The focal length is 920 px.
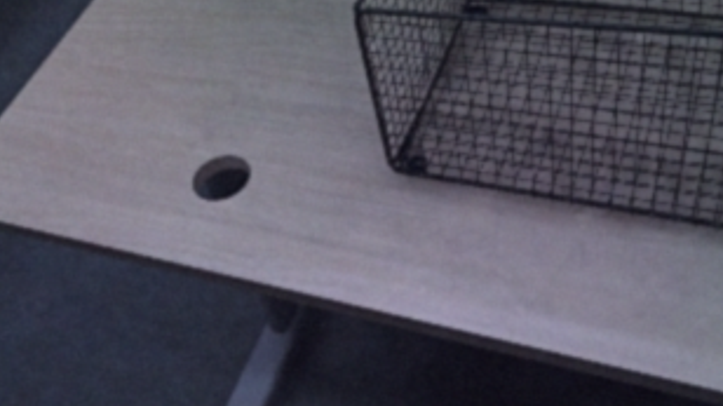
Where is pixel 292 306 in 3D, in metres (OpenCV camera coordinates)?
(-0.100, 0.146, 1.301)

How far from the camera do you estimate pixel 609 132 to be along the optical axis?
26.37 inches

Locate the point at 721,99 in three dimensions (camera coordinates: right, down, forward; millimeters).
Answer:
(250, -73, 672)

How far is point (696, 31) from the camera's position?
1.629ft

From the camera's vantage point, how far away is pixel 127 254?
2.272 ft

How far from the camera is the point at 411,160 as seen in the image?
0.66 m

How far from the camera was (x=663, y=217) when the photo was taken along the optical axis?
615mm

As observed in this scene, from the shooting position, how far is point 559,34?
0.74 m

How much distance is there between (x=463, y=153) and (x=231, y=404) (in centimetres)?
69.0

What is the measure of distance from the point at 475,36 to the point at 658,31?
0.27m

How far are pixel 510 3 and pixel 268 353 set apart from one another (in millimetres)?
679

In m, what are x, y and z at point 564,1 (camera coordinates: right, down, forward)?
(0.164, -0.165, 0.765)

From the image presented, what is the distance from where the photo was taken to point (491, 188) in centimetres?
65.5

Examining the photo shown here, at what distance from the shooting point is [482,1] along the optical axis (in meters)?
0.79

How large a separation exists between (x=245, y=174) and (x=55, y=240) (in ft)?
1.31

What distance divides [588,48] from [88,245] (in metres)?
0.42

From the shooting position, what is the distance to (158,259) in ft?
2.23

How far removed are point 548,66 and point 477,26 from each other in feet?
0.25
